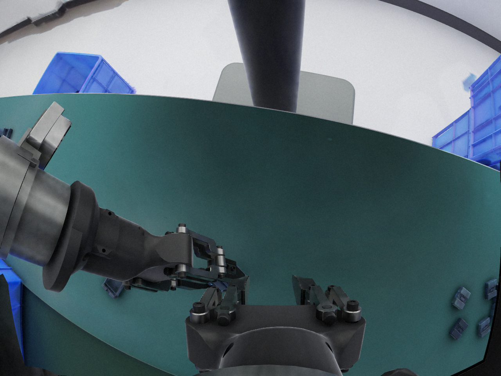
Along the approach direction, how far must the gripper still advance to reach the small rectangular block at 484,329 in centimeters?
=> approximately 3.9 cm
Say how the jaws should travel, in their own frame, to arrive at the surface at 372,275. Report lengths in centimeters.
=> 13.9 cm to the right, then 2.6 cm down, then 7.6 cm forward
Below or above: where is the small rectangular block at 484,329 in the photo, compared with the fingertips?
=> below
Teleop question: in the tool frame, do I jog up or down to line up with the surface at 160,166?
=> up
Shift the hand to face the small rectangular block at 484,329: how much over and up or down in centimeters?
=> 36.7 cm to the right, then 14.8 cm down
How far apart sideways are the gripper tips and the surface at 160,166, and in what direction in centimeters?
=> 15.8 cm to the left
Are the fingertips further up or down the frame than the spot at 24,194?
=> down
